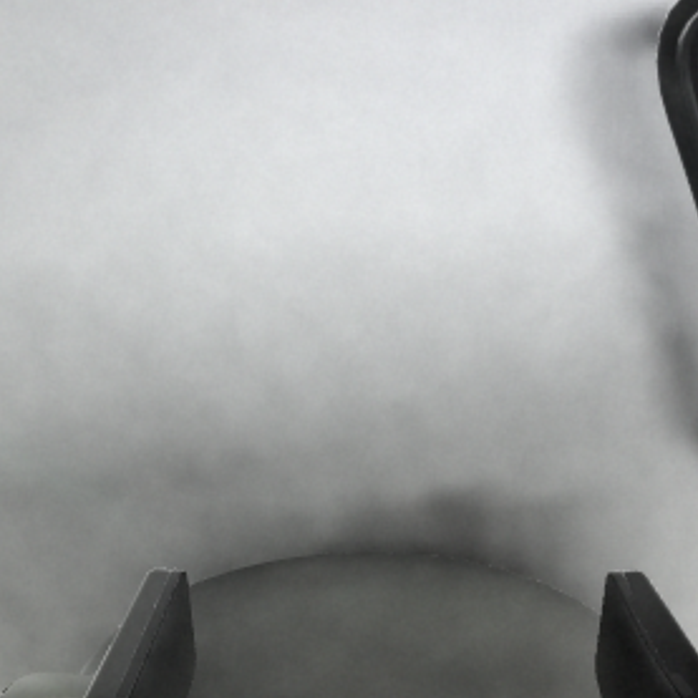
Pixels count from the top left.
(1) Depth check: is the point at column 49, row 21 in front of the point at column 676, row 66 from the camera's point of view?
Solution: no
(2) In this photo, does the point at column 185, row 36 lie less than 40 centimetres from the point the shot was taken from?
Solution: yes
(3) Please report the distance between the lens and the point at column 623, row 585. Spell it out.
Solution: twelve centimetres
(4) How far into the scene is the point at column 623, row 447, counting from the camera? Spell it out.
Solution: seventeen centimetres
